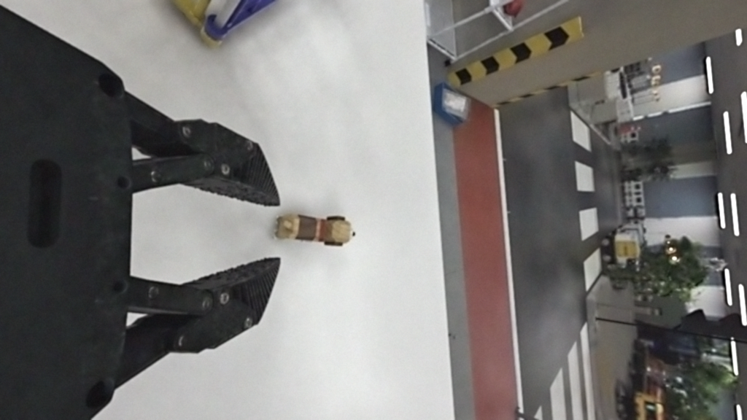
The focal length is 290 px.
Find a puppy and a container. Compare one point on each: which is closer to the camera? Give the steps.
Puppy: pixel (329, 228), depth ≈ 24.3 cm
Container: pixel (443, 105), depth ≈ 197.7 cm
Comparison: 24.3 < 197.7
Answer: puppy
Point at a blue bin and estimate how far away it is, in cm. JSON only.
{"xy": [439, 104], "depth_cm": 190.7}
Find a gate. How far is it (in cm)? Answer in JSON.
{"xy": [193, 12], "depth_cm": 20.5}
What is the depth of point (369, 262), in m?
0.328
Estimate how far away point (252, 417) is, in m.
0.227
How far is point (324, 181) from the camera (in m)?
0.291
